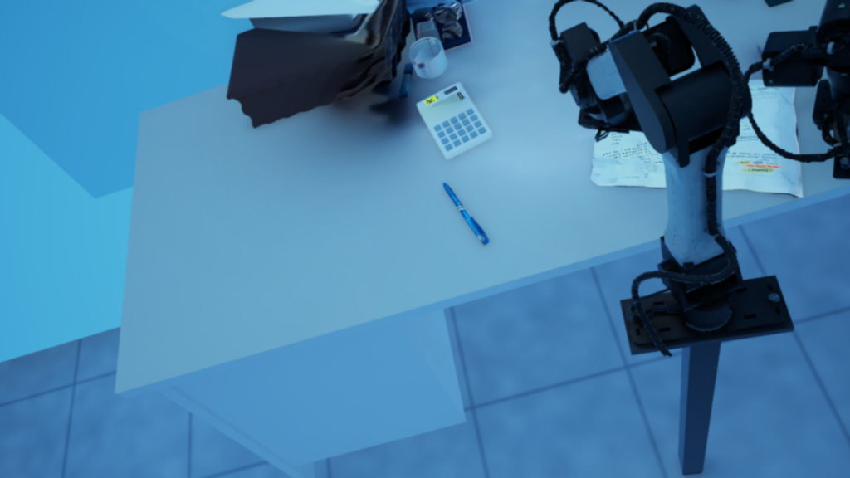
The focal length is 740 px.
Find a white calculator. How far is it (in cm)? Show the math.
Pixel: (451, 136)
Edge pixels: (430, 133), (476, 107)
Size in the image = √((476 − 430)² + (133 − 107)²) = 53 px
True size ≈ 9.2 cm
Depth = focal length × true size ÷ size in the image = 740 × 9.2 ÷ 53 = 128.5 cm
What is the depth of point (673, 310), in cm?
99.6
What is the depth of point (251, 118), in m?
1.446
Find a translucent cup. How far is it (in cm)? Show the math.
Pixel: (422, 51)
Edge pixels: (421, 38), (434, 77)
Size in the image = √((434 − 421)² + (77 − 38)²) = 41 px
True size ≈ 8.1 cm
Depth = focal length × true size ÷ size in the image = 740 × 8.1 ÷ 41 = 146.2 cm
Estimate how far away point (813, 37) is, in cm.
92.1
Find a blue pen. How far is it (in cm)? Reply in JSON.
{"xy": [476, 226], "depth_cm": 118.0}
